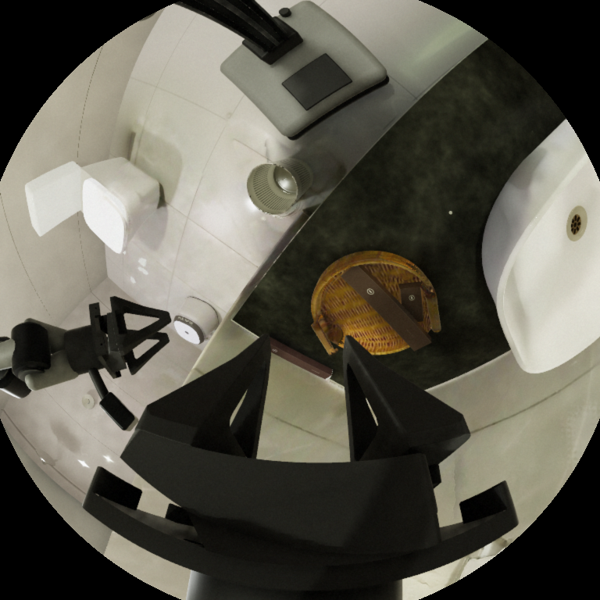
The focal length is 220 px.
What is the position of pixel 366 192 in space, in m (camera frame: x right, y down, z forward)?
(0.086, -0.141, 0.259)

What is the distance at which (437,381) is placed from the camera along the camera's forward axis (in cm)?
47.6

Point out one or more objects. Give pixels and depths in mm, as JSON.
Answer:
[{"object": "small dark brown box", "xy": [413, 296], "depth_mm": 317}, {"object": "long dark brown box", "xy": [386, 304], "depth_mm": 326}, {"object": "perforated waste bin", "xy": [279, 185], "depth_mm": 986}, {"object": "white toilet", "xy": [105, 187], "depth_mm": 770}]

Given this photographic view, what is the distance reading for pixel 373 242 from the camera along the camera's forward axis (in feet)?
0.993

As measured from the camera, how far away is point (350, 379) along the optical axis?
0.328 ft

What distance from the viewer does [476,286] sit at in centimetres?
29.1

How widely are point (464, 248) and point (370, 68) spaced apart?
27.57 inches

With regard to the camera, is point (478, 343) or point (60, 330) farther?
point (478, 343)

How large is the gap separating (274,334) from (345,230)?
11.59 inches

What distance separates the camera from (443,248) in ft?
0.897

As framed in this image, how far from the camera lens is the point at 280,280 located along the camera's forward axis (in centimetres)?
39.5

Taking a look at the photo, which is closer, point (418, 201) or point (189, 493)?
point (189, 493)

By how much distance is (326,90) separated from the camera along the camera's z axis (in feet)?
1.654

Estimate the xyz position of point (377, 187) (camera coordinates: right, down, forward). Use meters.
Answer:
(0.100, -0.146, 0.250)

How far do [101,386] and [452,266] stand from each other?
0.501 metres

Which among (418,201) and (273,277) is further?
(273,277)

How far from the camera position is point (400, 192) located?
24.5 cm

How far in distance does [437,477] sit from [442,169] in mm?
306
